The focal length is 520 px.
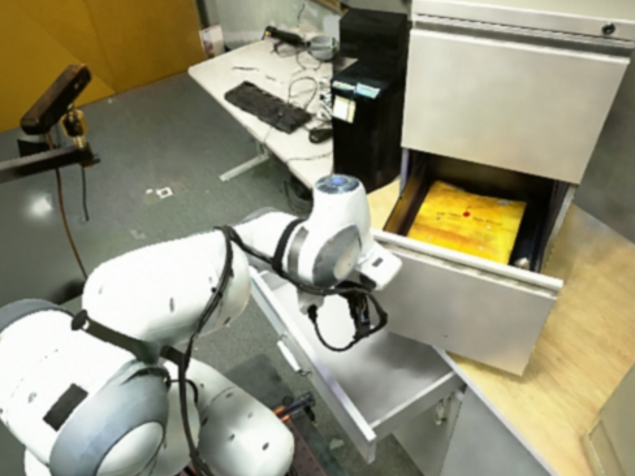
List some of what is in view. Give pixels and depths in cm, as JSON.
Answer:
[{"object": "keyboard", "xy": [251, 100], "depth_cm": 229.1}, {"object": "box", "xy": [383, 30], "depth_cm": 158.7}]

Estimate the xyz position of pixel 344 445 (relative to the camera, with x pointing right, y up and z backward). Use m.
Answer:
(0.100, -0.777, -1.947)

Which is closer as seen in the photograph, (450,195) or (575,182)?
(575,182)

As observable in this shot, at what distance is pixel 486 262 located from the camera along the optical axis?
931mm

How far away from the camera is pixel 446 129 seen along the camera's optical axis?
3.597 ft

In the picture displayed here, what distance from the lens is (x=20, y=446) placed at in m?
2.006

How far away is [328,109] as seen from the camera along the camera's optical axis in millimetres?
2183

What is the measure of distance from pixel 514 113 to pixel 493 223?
316mm

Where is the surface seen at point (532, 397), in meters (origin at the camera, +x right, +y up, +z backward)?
(0.459, -0.340, -1.110)

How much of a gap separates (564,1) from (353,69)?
2.712 feet

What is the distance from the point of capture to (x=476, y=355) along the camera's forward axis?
3.656 ft

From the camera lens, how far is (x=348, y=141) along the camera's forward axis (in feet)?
5.656

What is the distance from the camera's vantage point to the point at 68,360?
455 millimetres

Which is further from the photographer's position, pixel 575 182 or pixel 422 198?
pixel 422 198

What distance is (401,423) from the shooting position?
122.0 centimetres

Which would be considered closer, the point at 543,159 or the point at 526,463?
the point at 543,159

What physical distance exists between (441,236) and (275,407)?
1.835 ft

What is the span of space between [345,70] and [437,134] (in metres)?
0.634
